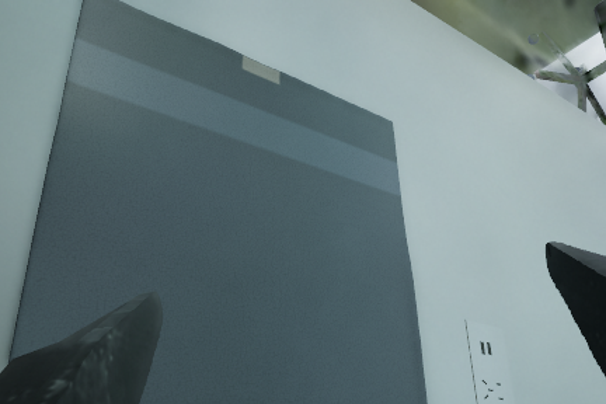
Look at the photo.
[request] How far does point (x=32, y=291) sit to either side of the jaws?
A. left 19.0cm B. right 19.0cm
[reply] A
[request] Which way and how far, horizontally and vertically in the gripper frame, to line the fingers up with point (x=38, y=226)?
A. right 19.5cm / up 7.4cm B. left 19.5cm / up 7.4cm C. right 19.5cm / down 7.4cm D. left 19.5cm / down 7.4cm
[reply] D
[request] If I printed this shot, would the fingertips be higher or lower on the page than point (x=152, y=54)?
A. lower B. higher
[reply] A
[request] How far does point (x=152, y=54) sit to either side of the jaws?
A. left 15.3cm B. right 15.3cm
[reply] A
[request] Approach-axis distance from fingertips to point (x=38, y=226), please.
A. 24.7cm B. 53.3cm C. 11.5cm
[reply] A
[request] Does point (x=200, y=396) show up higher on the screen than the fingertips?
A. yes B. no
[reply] B
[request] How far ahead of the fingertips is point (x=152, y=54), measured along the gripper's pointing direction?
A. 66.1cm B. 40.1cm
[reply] B
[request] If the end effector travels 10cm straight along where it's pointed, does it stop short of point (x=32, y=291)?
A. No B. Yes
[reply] B
